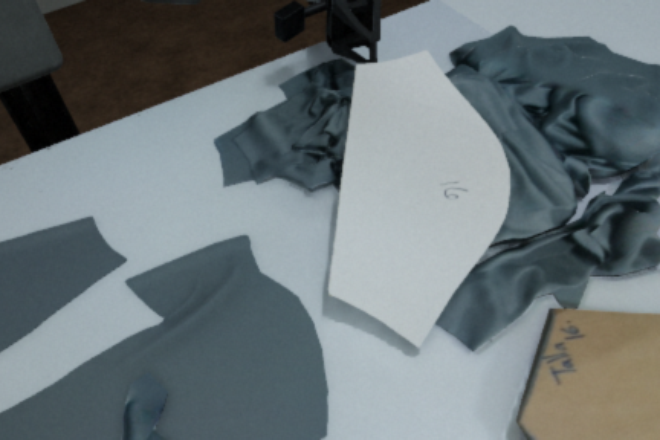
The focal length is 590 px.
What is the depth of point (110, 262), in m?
0.71
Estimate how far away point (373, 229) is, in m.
0.63
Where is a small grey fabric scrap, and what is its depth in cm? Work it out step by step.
Pixel: (133, 428)
Endpoints: (125, 405), (165, 405)
Apparent size = 165 - 125 = 40 px
True size ~ 3.9 cm
Depth = focal length * true size / apparent size = 590 * 3.9 / 40 = 57.5 cm
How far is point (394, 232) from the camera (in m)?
0.63
